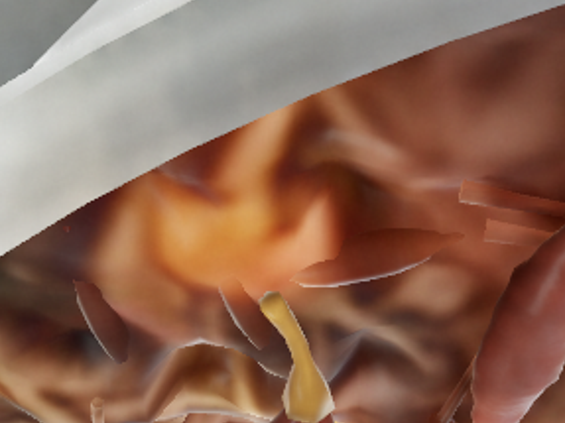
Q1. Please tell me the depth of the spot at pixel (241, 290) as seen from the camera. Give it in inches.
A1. Estimated at 4.8in.

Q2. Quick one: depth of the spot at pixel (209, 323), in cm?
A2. It's about 12.9cm away.

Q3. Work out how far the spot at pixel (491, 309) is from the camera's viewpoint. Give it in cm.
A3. Approximately 12.4cm.

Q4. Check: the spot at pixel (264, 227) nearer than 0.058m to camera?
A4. no

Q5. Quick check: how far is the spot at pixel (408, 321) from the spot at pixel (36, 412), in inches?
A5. About 2.0in.

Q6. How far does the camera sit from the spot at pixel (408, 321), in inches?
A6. It's 5.0in away.

